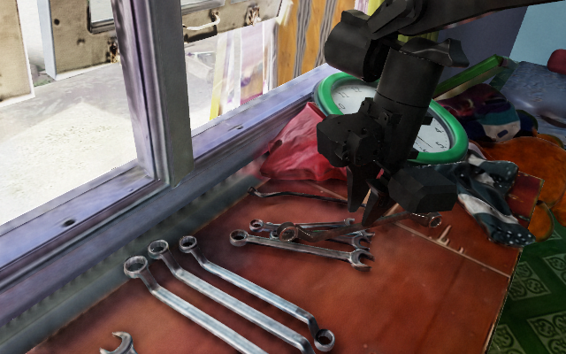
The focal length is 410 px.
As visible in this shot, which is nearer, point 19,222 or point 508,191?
point 19,222

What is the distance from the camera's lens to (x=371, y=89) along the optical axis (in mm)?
774

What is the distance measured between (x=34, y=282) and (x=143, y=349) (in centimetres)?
11.6

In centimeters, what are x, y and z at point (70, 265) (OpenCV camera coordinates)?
(-20.7, 8.5, 39.5)

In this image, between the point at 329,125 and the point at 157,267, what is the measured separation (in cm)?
24.6

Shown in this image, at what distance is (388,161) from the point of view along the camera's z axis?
0.433m

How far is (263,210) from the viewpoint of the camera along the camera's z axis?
54.8 centimetres

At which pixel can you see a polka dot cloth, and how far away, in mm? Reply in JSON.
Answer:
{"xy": [473, 177], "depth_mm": 621}

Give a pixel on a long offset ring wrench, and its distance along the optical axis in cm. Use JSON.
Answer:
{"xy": [147, 276], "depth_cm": 42.1}

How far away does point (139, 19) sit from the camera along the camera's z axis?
36.9cm

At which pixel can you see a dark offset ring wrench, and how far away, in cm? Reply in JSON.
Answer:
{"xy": [312, 237], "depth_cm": 47.9}

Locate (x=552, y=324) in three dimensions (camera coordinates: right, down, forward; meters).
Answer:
(0.854, 0.467, 1.291)

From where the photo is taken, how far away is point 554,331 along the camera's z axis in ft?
4.164

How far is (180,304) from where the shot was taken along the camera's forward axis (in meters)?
0.404

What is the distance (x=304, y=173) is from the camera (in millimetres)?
600

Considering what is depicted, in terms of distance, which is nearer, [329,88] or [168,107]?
[168,107]

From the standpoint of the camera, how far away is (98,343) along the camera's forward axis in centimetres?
37.7

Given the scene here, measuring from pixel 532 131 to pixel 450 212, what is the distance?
0.774 meters

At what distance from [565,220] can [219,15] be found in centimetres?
102.2

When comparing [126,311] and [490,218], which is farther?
[490,218]
